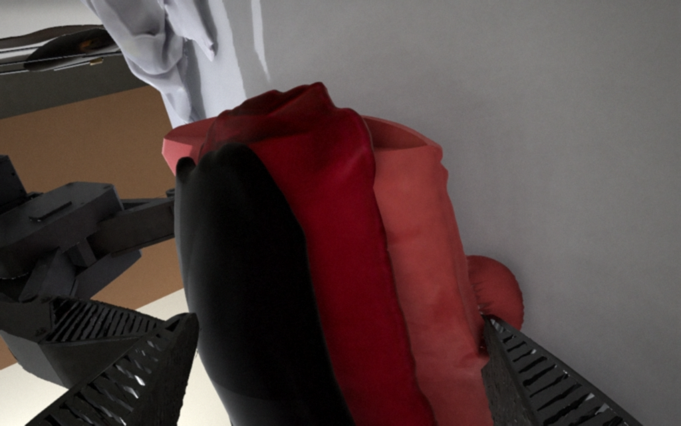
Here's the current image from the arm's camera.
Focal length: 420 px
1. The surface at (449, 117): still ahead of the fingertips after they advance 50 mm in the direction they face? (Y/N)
N.
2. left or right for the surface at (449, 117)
Right.
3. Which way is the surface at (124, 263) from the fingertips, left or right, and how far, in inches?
Left: 5.6 in.
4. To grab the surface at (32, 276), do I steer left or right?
Left.
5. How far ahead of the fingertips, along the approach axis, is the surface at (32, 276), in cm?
Roughly 5.0 cm.
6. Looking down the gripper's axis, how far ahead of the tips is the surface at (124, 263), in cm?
Roughly 10.0 cm.
